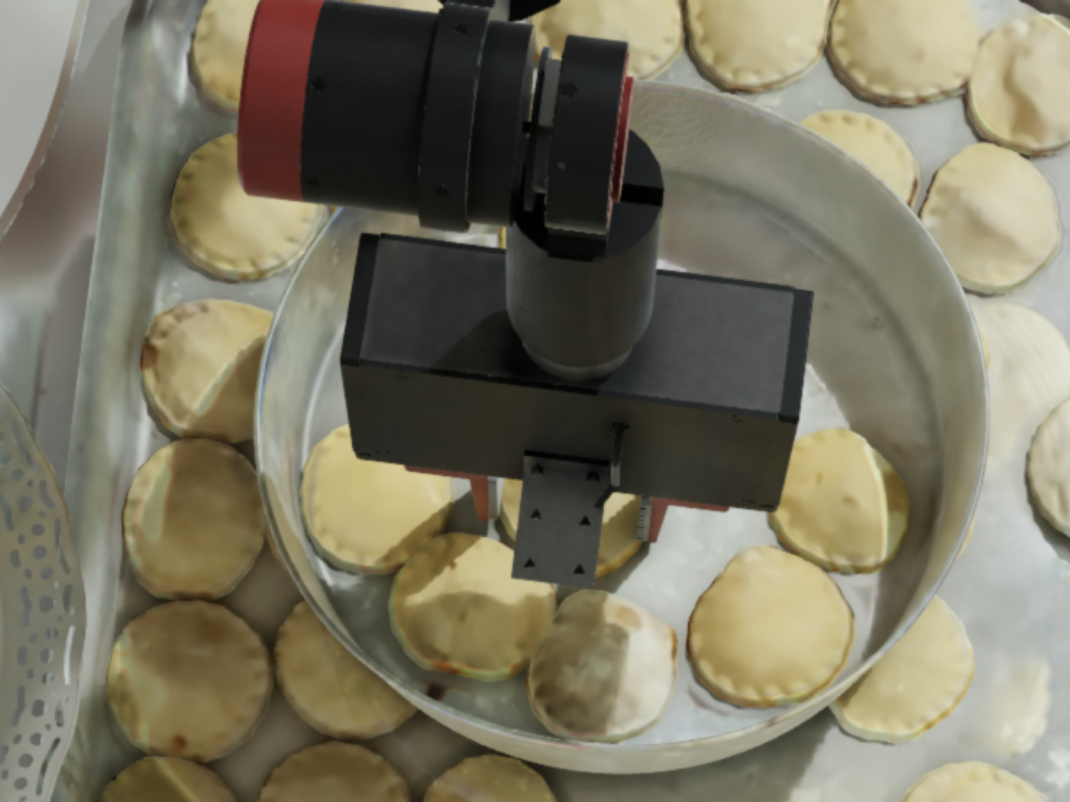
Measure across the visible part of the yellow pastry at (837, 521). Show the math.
True size ~ 4.9 cm
Endpoints: (821, 567), (867, 443)
Size in the image = sqrt((867 - 821)**2 + (567 - 443)**2) = 132 px
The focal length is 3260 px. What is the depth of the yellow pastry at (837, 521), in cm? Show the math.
Distance = focal length * true size / size in the image = 3260 * 4.9 / 132 = 121.0 cm
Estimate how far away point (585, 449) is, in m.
1.029
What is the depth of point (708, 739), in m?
1.074
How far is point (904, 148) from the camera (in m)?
1.214
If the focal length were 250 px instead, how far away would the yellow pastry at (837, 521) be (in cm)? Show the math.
Distance = focal length * true size / size in the image = 250 * 4.9 / 132 = 9.3 cm
